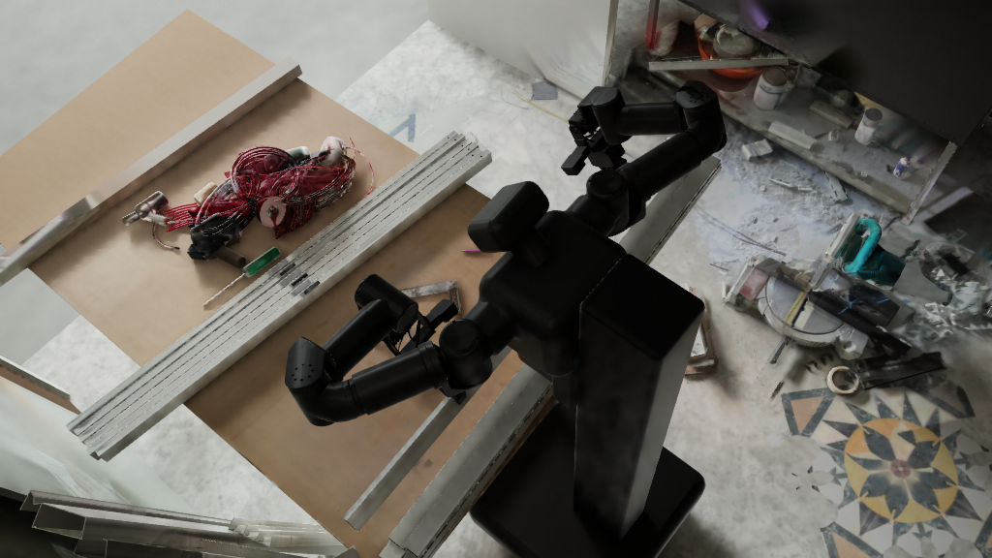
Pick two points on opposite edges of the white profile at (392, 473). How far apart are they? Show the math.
Real span ≈ 36.0 cm
Edge pixels: (350, 524), (455, 400)
Span in pixels = √((455 − 350)² + (524 − 400)²) = 162 px
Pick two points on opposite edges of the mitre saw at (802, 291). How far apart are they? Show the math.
Real span ≈ 62.3 cm
Edge pixels: (724, 298), (894, 284)
Span in pixels = √((894 − 724)² + (298 − 284)²) = 171 px
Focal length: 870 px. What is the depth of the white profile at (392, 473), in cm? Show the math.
Distance = focal length × real span / span in pixels = 870 × 36.0 / 162 = 193.3 cm
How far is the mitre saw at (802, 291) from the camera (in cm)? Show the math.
Distance = focal length × real span / span in pixels = 870 × 62.3 / 171 = 317.0 cm
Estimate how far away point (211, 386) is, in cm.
223.1
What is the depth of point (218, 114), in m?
2.628
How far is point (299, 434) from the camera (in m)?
2.150
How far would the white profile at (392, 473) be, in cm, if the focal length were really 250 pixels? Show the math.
Distance = focal length × real span / span in pixels = 250 × 36.0 / 162 = 55.6 cm
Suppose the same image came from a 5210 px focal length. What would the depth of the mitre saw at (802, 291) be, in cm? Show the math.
Distance = focal length × real span / span in pixels = 5210 × 62.3 / 171 = 1898.1 cm
